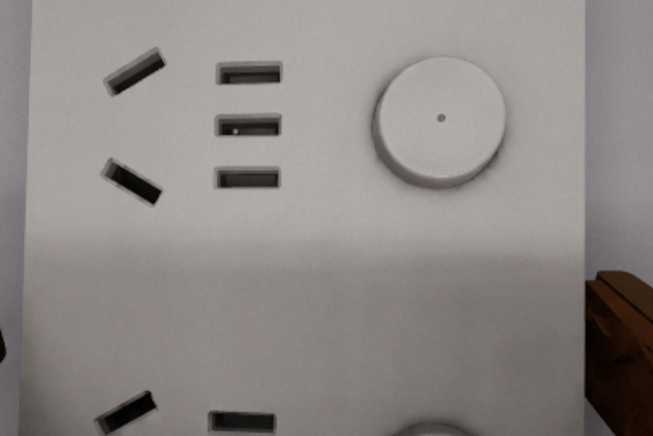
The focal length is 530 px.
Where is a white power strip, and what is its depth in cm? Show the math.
Position in the image: (234, 21)
Endpoints: (24, 264), (585, 267)
Size in the image = sqrt((585 - 24)**2 + (267 - 264)**2) = 561 px
Physical size ~ 6.6 cm
Depth = focal length * physical size / size in the image = 530 * 6.6 / 561 = 6.2 cm
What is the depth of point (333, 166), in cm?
6.3
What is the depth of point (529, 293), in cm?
6.0
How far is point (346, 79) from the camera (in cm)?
6.3
